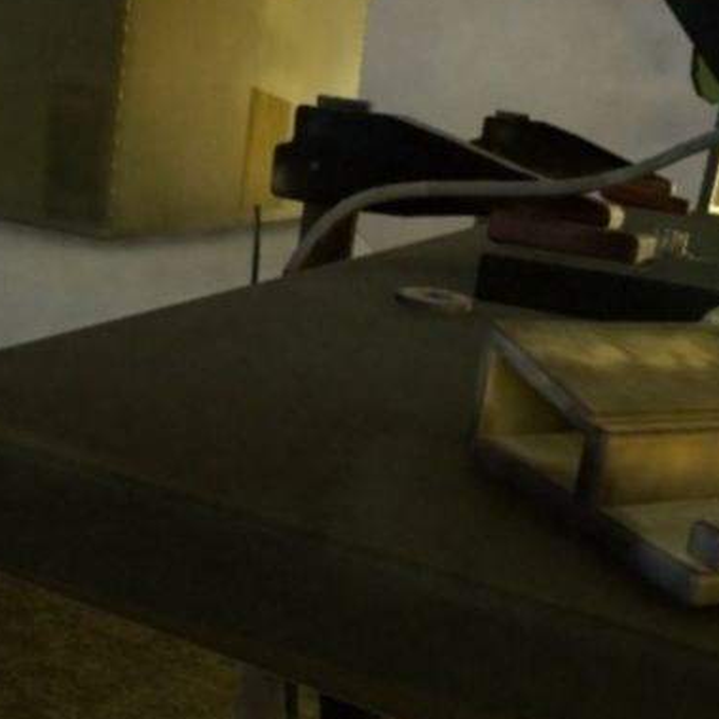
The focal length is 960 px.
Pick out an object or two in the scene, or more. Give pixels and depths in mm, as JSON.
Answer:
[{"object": "cord", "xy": [471, 188], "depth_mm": 275}, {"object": "metal bracket", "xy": [697, 492], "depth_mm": 119}]

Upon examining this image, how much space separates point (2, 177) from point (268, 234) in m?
0.194

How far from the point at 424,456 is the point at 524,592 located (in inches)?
1.50

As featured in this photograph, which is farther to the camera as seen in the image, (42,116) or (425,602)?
(42,116)

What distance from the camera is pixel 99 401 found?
0.141 meters

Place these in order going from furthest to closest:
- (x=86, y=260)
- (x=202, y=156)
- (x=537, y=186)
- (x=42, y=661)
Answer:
1. (x=42, y=661)
2. (x=202, y=156)
3. (x=86, y=260)
4. (x=537, y=186)

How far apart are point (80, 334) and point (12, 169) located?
0.441 m

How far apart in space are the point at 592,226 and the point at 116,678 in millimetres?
1242

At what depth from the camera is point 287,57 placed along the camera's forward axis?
718 mm

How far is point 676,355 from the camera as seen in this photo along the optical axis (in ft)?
0.440

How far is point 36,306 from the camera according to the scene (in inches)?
15.32

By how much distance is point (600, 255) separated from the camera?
0.272 m

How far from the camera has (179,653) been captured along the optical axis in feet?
4.681

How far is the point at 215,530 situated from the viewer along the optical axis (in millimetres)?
110

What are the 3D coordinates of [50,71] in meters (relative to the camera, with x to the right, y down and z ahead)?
(-0.180, -0.168, 0.549)

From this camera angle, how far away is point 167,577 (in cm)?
11.4

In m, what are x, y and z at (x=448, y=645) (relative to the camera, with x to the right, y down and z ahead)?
(0.009, 0.030, 0.102)
